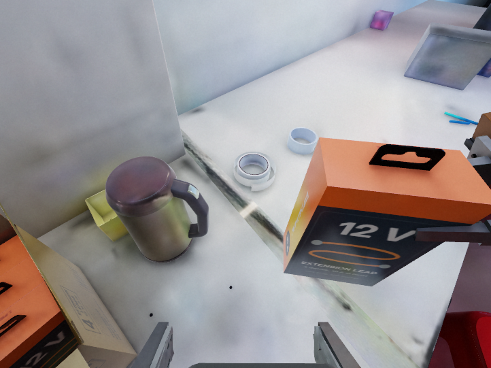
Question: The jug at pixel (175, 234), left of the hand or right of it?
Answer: left

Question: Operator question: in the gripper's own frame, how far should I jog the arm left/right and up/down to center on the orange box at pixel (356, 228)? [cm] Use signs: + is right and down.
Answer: 9.8, -2.6

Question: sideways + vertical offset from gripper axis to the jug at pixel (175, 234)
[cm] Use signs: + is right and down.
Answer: -12.1, 5.5

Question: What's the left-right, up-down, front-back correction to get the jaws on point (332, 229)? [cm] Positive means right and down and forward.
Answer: 8.1, -2.3, 9.5

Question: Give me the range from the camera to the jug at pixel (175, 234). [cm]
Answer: 44.7

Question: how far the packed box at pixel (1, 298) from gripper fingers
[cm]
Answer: 37.1

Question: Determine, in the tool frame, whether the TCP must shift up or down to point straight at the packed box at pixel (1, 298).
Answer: down

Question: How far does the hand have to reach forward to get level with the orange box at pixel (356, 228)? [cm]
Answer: 8.9

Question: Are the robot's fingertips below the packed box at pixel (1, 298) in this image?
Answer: yes

